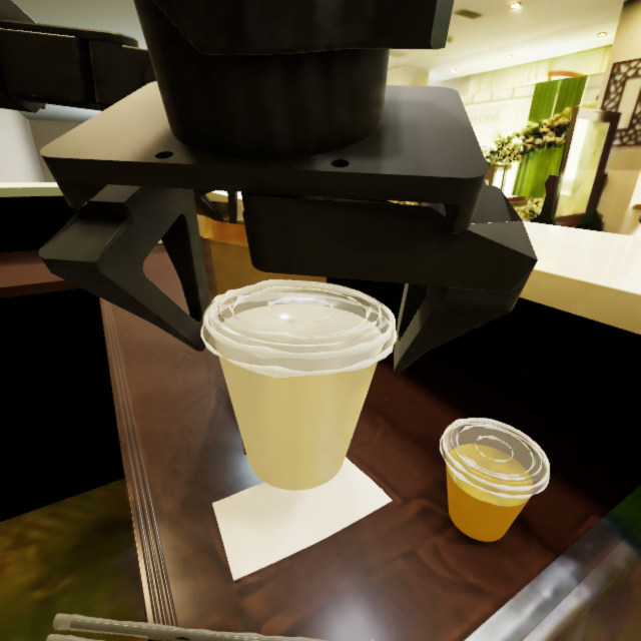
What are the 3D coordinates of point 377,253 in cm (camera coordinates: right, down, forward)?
(1.4, -1.6, 9.1)

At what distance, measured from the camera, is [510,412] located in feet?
1.68

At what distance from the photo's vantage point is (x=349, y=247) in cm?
9.1

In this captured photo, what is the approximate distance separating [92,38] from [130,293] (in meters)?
0.44

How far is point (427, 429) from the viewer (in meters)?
0.48

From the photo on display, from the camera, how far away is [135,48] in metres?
0.40

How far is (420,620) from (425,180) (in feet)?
1.07

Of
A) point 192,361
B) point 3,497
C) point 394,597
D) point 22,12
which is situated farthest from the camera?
point 3,497

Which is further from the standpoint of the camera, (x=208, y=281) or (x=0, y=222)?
(x=0, y=222)

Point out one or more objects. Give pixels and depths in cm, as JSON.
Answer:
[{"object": "white paper napkin", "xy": [259, 533], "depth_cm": 33.4}]

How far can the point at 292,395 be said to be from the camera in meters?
0.14

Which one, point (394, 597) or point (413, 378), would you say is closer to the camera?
point (394, 597)

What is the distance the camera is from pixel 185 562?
1.026ft

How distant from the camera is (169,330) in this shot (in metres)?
0.15

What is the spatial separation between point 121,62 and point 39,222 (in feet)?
4.16

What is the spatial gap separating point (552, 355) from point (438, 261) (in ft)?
1.56

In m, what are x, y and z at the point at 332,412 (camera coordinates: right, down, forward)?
(0.005, 0.038, 0.153)

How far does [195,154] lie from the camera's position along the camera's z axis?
8.3cm
